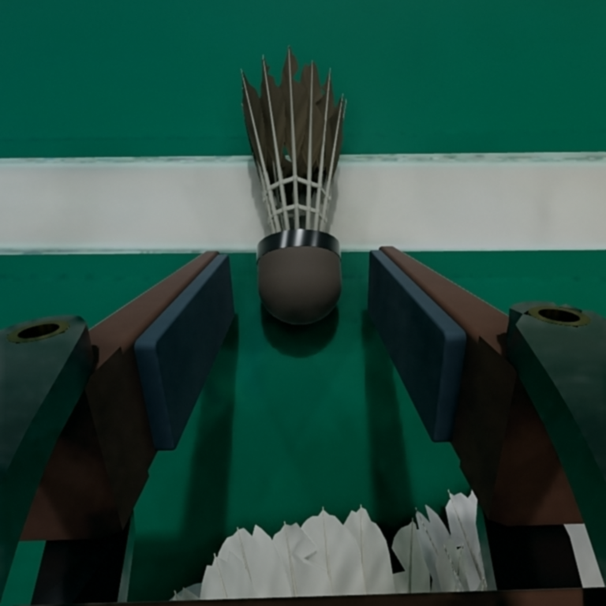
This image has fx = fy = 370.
Q1. Who's farther from the camera here, the surface at (382,517) or the surface at (561,301)?
A1. surface at (561,301)

Q2. Would you say the dark brown shuttlecock at pixel (314,125) or the surface at (9,99) is farther from the camera?
A2. surface at (9,99)

Q3. Depth to the surface at (238,262), please. [cm] Just the number.
A3. 13.0

